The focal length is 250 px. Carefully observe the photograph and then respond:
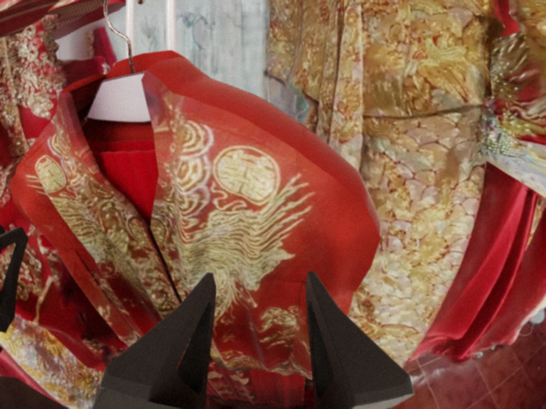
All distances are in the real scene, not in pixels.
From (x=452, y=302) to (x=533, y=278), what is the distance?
0.581 ft

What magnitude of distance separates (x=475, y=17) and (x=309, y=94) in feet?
0.886

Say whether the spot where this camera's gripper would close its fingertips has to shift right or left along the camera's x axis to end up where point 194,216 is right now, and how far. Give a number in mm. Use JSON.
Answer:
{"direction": "left", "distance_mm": 55}

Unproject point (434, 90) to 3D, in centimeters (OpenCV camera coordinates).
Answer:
(14.4, -10.2, 17.9)

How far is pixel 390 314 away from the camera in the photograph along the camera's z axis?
35.3 cm

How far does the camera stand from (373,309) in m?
0.361

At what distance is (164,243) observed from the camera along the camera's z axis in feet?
0.774

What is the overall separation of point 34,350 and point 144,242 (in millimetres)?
369

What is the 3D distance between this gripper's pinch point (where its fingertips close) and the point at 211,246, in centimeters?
11.2

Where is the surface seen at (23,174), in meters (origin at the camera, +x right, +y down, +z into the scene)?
(-0.272, -0.033, 0.179)

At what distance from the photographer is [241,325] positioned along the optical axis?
31.9 cm

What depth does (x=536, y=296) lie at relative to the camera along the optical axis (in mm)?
271

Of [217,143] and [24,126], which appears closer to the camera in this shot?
[217,143]

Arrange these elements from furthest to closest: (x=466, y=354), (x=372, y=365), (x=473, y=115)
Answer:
(x=466, y=354) → (x=473, y=115) → (x=372, y=365)

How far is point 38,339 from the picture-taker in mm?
272

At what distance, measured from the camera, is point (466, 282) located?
11.76 inches

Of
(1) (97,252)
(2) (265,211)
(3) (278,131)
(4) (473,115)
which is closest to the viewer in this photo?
(3) (278,131)

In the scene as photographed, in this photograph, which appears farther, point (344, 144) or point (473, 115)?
point (344, 144)

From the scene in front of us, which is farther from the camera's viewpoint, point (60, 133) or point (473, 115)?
point (473, 115)

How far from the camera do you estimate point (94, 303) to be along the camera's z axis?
0.333 meters

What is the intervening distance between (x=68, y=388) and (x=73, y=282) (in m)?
0.278

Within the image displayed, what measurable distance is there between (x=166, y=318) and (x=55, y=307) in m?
0.365

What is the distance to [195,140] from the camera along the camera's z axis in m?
0.161

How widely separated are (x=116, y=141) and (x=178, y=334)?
221 mm

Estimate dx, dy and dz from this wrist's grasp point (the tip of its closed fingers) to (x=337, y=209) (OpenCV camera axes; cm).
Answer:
(5.0, -3.6, 3.6)

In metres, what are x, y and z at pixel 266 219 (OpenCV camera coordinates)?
(-0.005, 0.011, 0.183)

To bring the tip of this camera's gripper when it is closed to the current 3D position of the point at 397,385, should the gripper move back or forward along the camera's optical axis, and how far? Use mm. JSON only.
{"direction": "back", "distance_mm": 77}
